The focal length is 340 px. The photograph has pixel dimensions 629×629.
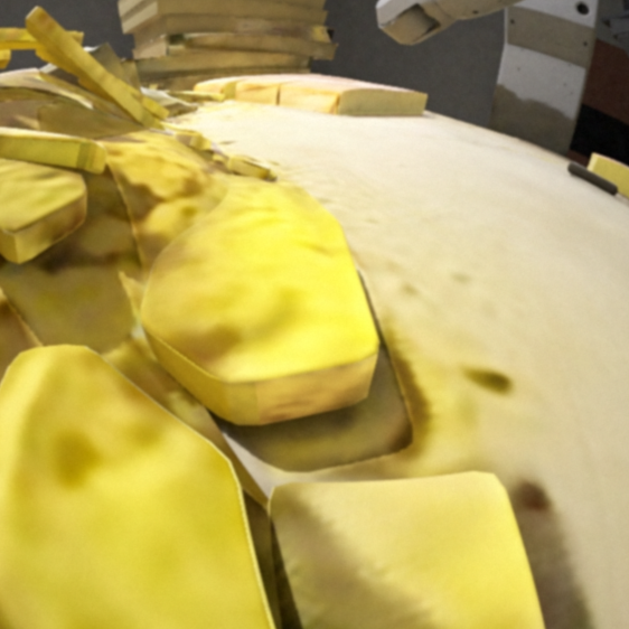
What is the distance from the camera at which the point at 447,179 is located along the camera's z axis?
180 millimetres

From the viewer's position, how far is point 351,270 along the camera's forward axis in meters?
0.07

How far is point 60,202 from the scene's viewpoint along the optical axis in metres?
0.05

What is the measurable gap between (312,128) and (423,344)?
0.856 ft

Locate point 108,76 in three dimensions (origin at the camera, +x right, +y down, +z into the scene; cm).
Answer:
(-8.8, -9.8, 9.7)

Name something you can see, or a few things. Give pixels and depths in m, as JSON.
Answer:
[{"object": "yellow chunk", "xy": [280, 353], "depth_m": 0.050}, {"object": "long dark knife", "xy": [603, 182], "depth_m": 0.277}, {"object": "cake trimming", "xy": [28, 225], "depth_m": 0.040}, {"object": "sponge cake block", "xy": [245, 93], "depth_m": 0.415}]

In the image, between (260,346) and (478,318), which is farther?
(478,318)

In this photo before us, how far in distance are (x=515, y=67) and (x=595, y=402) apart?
28.98 inches

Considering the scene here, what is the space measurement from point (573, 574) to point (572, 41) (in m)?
0.76

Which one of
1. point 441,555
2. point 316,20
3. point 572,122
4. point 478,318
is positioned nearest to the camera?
point 441,555

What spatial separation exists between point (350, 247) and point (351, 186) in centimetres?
6.1

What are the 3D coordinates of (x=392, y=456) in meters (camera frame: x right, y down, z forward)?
(0.013, 0.025, 0.054)

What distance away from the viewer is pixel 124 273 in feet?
0.21

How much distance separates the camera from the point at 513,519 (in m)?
0.03

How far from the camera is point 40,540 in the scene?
0.069ft

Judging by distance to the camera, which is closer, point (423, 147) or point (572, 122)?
point (423, 147)

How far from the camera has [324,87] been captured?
34.7 centimetres

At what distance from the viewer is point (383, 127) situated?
1.024 ft
